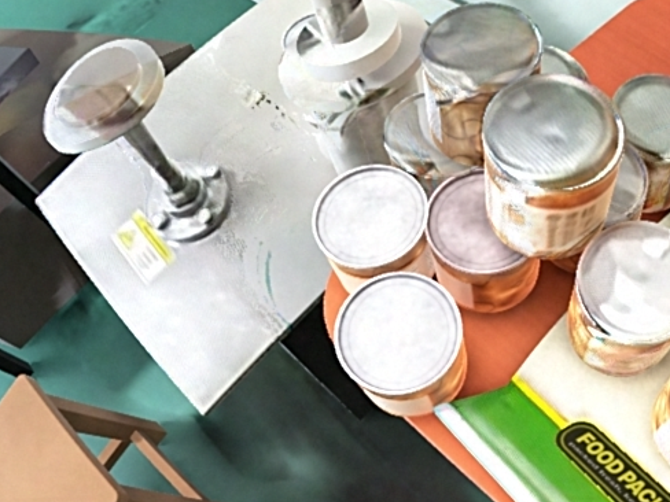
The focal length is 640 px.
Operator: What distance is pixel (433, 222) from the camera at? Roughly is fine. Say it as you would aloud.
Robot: forty-four centimetres
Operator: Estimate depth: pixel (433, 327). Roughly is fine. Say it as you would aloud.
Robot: forty centimetres
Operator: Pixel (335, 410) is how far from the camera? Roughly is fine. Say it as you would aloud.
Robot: one hundred twenty-two centimetres
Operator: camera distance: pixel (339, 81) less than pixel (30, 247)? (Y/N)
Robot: Y
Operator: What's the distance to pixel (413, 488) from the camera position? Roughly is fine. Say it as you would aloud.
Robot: one hundred twelve centimetres
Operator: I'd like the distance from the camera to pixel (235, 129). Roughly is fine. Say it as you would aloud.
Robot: eighty-one centimetres
